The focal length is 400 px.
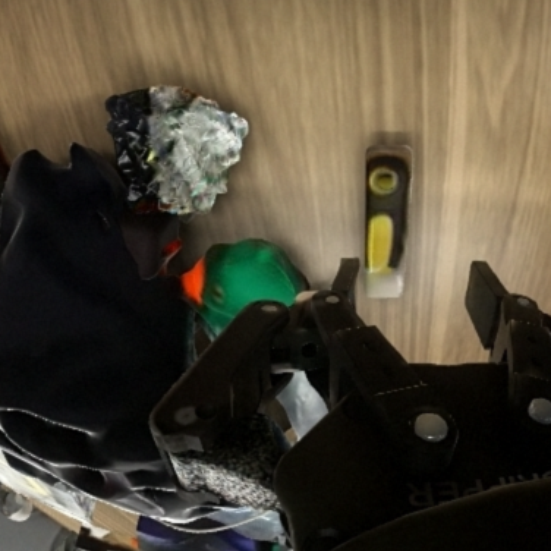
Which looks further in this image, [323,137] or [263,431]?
[323,137]

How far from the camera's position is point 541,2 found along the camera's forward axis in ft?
0.471

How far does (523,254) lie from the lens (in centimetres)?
24.1

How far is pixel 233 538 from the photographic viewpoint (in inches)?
21.90

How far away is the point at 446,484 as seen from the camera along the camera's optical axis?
0.061 m

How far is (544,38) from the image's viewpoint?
6.13 inches

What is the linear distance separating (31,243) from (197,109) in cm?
12.1

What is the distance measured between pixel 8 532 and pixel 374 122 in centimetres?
150.7

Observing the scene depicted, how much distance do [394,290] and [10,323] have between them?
0.798 ft

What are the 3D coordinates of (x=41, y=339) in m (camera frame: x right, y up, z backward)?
(-0.134, -0.035, -0.202)

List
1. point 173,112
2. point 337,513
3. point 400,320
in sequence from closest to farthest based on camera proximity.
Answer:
point 337,513 → point 173,112 → point 400,320

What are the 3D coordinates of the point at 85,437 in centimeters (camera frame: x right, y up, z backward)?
(-12.1, -9.9, -22.0)

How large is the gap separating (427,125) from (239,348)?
0.171m

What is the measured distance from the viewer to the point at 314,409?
0.880ft

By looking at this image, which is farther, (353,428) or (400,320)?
(400,320)

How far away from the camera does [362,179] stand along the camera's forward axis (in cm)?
22.9

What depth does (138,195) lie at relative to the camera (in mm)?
216
